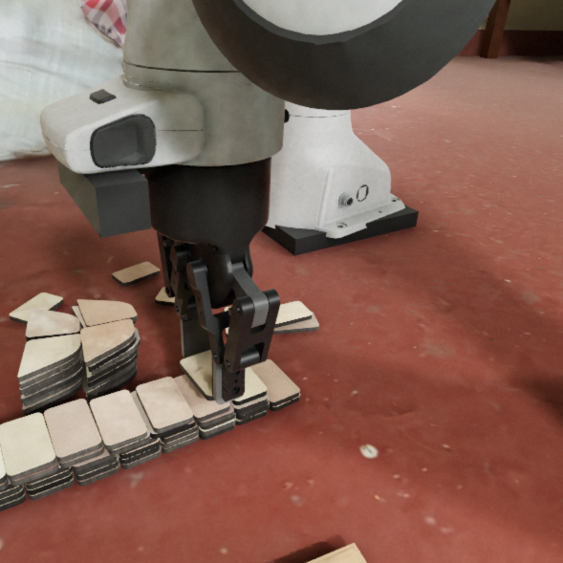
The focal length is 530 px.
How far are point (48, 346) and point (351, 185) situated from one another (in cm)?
41.9

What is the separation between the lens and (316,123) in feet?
2.017

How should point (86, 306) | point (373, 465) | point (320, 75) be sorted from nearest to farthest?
point (320, 75), point (373, 465), point (86, 306)

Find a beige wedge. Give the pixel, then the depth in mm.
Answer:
[108,335], 413 mm

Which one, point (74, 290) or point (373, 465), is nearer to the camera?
point (373, 465)

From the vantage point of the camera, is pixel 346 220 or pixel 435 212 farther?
pixel 435 212

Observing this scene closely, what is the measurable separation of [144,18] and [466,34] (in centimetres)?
15.9

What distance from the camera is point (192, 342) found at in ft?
1.302

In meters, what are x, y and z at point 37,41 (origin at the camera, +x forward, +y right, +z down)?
(0.811, -0.385, -0.379)

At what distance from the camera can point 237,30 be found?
0.155 meters

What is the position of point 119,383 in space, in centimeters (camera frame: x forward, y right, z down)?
(42.4, -13.1, 8.3)

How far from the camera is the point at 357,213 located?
0.704m

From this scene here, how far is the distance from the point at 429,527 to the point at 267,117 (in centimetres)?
26.7

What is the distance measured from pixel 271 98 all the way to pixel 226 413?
0.224 metres

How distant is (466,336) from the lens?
520mm

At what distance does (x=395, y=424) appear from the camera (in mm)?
412

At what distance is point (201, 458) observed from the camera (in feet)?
1.222

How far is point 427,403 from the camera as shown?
435 mm
